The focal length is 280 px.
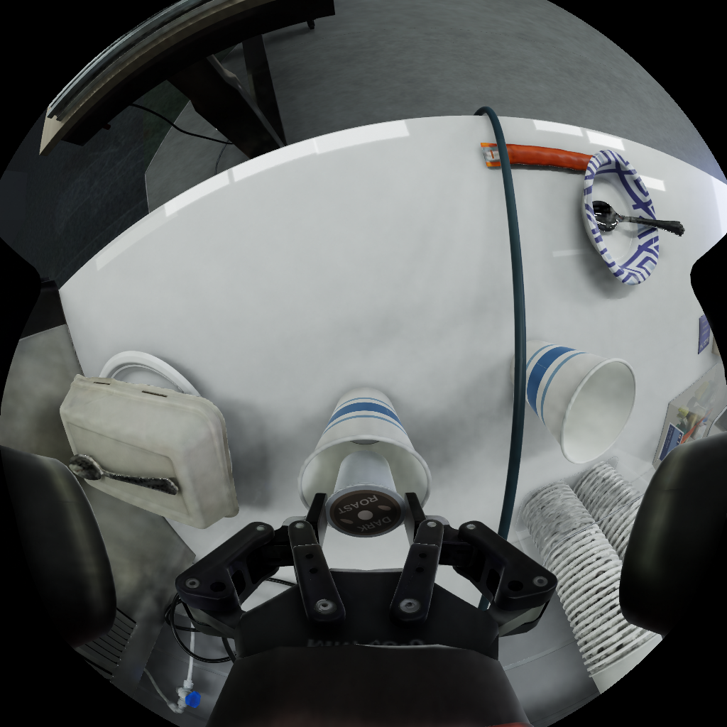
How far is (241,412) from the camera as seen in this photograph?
0.280 metres

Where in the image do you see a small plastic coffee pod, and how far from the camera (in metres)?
(367, 508), 0.150 metres

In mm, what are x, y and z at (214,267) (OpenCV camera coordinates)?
(-144, -93, 233)

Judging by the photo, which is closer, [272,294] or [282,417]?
[272,294]

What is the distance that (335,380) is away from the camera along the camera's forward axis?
268 millimetres

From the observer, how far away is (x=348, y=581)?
81mm

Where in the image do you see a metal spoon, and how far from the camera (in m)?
[87, 463], 0.190 m

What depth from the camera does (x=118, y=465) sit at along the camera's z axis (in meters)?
0.194

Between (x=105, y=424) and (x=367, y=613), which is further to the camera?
(x=105, y=424)

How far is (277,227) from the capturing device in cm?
22.4

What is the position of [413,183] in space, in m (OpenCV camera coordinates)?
(0.044, -0.160, 0.212)

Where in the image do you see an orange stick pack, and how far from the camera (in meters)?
(542, 157), 0.185 meters

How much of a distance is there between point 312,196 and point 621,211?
362mm

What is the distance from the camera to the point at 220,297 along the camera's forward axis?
0.795 ft

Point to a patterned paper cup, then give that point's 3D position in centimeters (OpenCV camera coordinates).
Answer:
(595, 407), at (21.4, 4.1, 19.5)

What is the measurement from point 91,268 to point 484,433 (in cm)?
52.7

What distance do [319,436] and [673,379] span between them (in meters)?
0.590

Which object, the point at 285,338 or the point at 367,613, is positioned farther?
the point at 285,338

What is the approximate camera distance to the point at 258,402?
27.6cm

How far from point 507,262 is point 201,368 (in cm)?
32.9

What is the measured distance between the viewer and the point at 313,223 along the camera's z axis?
0.223 m
